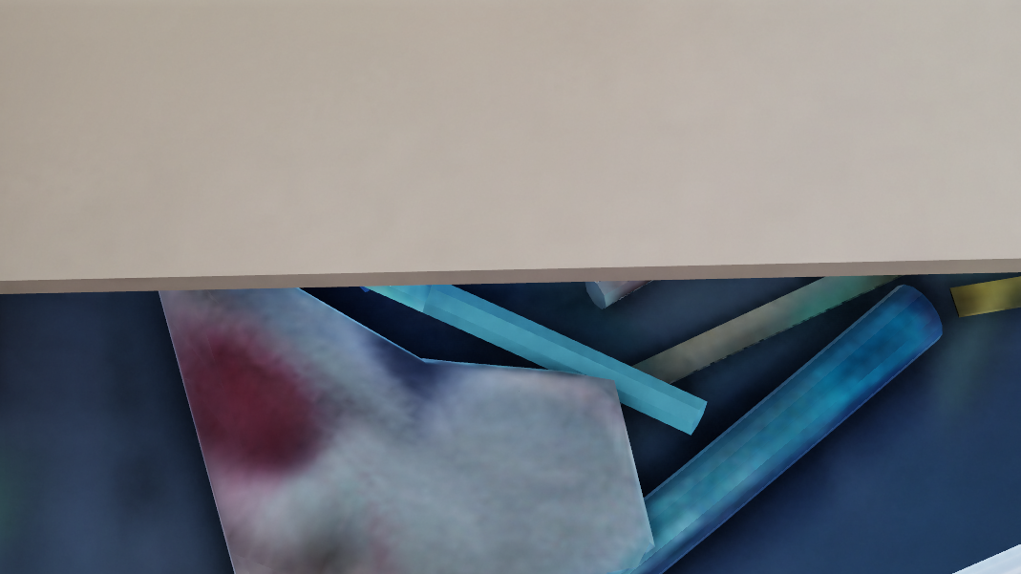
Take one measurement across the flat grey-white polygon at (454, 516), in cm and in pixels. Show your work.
Real size ≈ 5.7 cm
Endpoints: (198, 441), (632, 569)
Size in pixels = sqrt((632 - 198)^2 + (569 - 441)^2) = 452 px
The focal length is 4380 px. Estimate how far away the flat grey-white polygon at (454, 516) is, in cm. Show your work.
Distance from the camera = focal length * real size / size in pixels = 4380 * 5.7 / 452 = 55.2 cm
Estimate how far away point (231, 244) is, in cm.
52.4
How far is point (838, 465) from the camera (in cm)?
57.3
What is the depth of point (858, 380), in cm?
57.2
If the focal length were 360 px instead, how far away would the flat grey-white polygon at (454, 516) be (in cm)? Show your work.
Distance from the camera = focal length * real size / size in pixels = 360 * 5.7 / 452 = 4.5 cm
